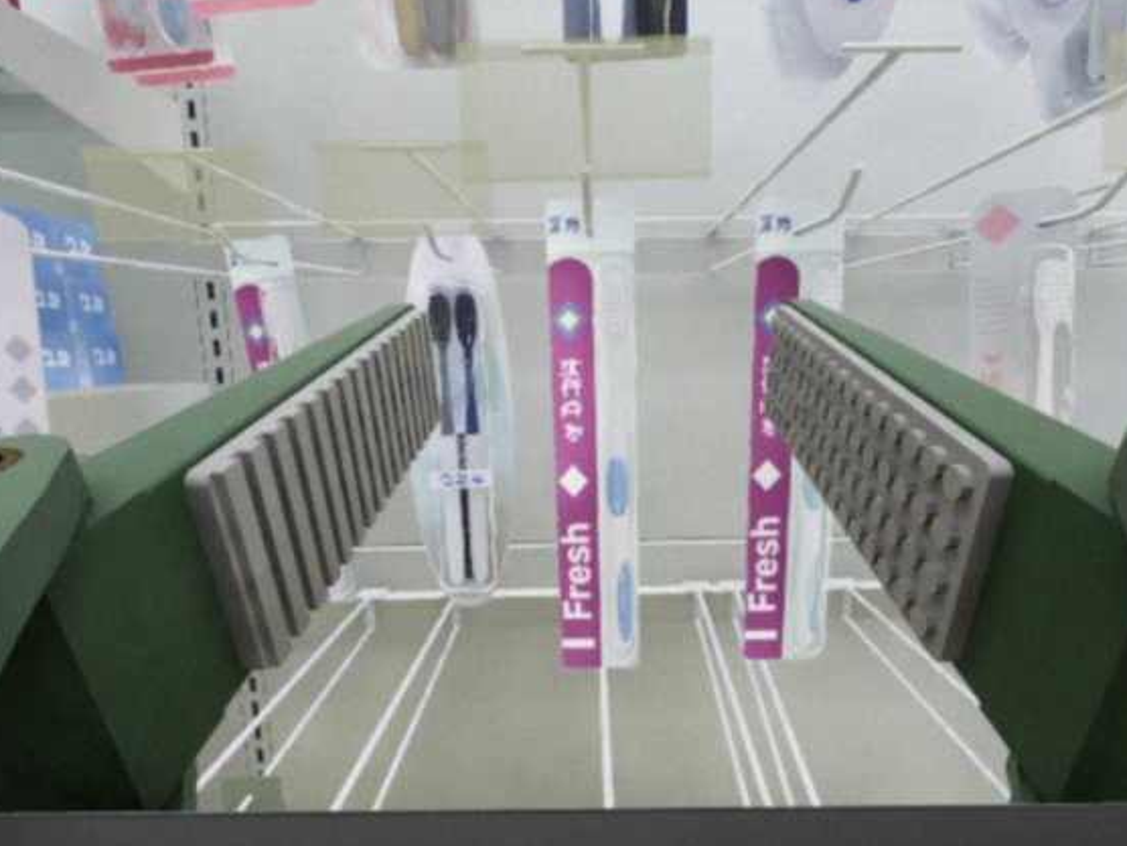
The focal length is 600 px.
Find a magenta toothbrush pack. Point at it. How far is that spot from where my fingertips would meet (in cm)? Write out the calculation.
Where the fingertips would meet: at (600, 355), depth ≈ 12.0 cm
Magenta toothbrush pack: at (590, 392), depth ≈ 30.0 cm
Forward = object depth − fingertip depth = 30.0 − 12.0 = 18.0 cm
Right of the fingertips ≈ -0.5 cm
Down from the fingertips ≈ -0.5 cm
Total distance = √(forward² + right² + down²) = √(18.0² + (-0.5)² + (-0.5)²) = 18.0 cm
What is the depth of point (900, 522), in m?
0.06
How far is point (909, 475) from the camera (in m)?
0.06
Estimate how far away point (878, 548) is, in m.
0.07
